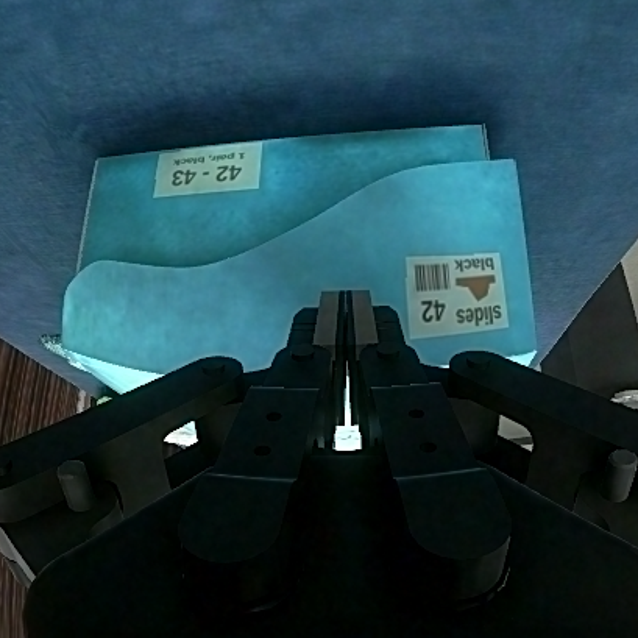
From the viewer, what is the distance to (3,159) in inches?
10.30

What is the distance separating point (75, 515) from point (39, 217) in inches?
11.29

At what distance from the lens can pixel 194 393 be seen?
10.4cm

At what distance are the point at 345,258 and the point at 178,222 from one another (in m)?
0.083

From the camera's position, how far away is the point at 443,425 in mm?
83

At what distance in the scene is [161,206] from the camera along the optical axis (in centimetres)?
24.7

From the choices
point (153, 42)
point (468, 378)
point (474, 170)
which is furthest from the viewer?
point (474, 170)

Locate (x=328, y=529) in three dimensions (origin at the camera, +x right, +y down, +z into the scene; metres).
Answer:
(0.001, 0.029, 0.072)

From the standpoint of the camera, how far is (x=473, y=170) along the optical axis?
0.738ft

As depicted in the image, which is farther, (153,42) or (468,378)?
(153,42)

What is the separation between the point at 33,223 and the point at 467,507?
1.112 feet

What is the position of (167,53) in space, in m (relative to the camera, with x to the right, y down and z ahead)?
(-0.063, -0.106, 0.202)

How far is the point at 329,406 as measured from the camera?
118 mm

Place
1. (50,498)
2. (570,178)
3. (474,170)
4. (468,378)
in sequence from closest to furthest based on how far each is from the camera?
(50,498), (468,378), (474,170), (570,178)

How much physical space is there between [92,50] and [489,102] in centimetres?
17.7

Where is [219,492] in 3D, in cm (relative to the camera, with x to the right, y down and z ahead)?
(-1.2, 2.2, 6.7)

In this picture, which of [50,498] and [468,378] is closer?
[50,498]

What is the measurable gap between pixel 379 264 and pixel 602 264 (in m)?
0.258

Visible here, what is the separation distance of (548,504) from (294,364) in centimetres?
5.9

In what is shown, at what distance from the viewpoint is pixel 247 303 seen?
216mm

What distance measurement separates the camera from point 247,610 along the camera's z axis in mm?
59

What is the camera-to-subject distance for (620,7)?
0.568 feet

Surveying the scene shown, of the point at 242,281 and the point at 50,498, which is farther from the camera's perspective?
the point at 242,281
